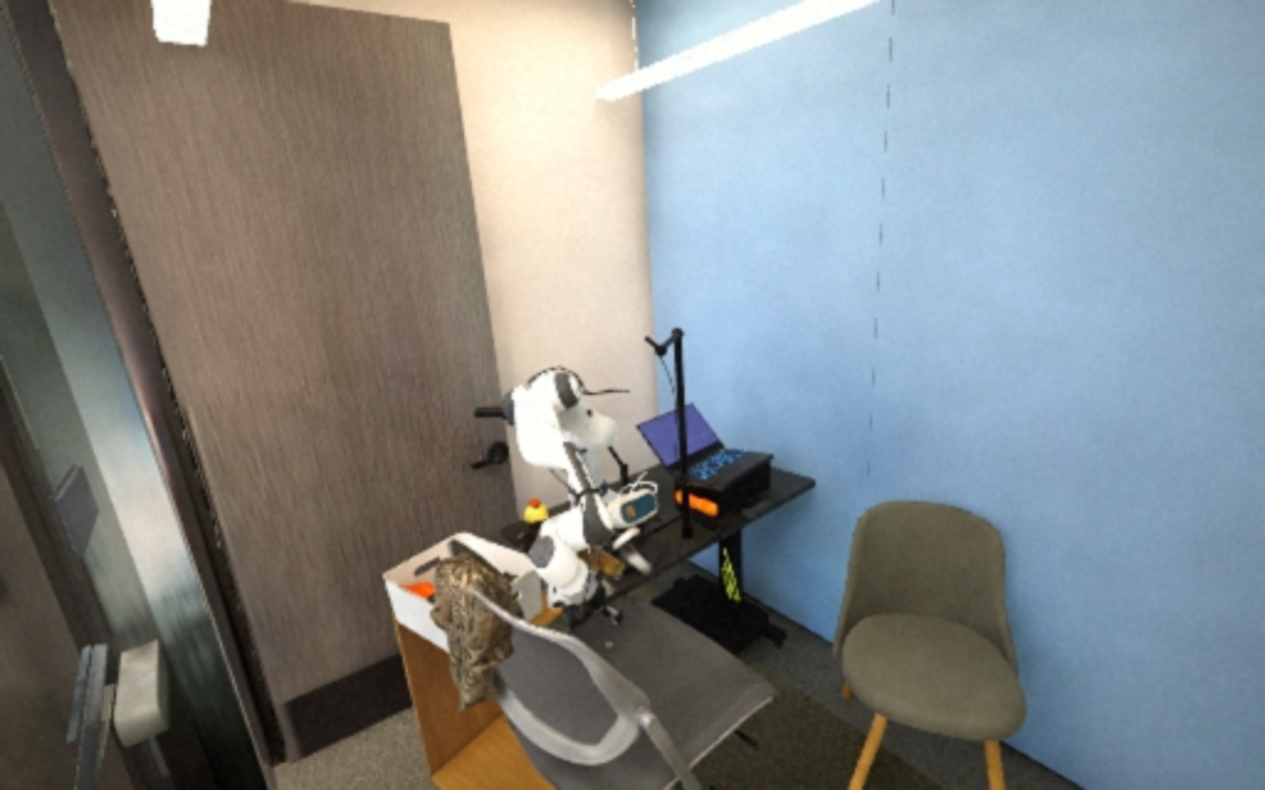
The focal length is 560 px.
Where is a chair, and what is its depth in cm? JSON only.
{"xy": [925, 571], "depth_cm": 186.7}
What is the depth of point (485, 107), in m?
2.097
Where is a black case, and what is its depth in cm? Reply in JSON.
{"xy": [739, 490], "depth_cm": 201.2}
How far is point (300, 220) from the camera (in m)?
1.675
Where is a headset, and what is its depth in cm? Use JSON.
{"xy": [633, 504], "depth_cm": 167.8}
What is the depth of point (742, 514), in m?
1.982
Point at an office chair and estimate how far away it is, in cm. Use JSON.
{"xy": [552, 697], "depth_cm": 100.1}
